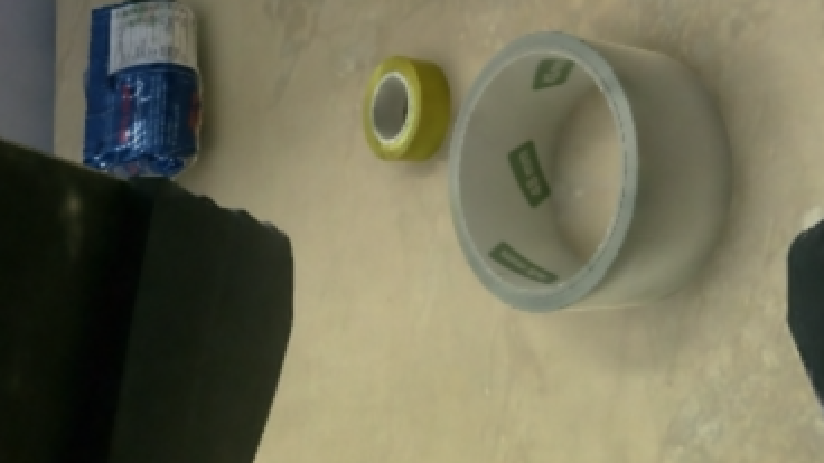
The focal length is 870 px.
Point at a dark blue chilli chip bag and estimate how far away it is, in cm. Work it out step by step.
Position in the image: (148, 124)
Opposite edges: (83, 88), (201, 88)
Span in pixels = 201 - 83 = 118 px
True span ≈ 8.2 cm
Distance = focal length · true span / span in pixels = 870 · 8.2 / 118 = 60.5 cm
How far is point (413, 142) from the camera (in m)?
0.384
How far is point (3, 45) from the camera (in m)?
1.005
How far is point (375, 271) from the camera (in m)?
0.429
